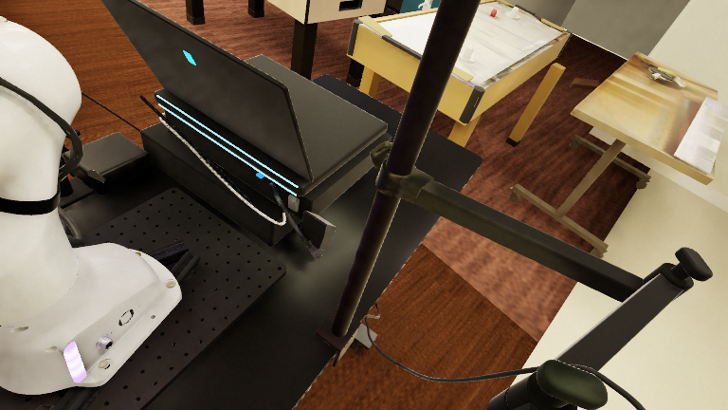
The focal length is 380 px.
Can you tell how far pixel x=434, y=171 is from the camera, in cm? Number only.
Answer:
104.2
Can you tell how far the laptop located at x=287, y=119 is from the camera, in cm? Number only.
Answer:
49.9
Can you tell how far pixel x=205, y=399 is from the camera, in cm? Number only.
Answer:
53.6
Can you tell how far pixel x=321, y=154 is from the camera, in cm? Number only.
Answer:
70.8
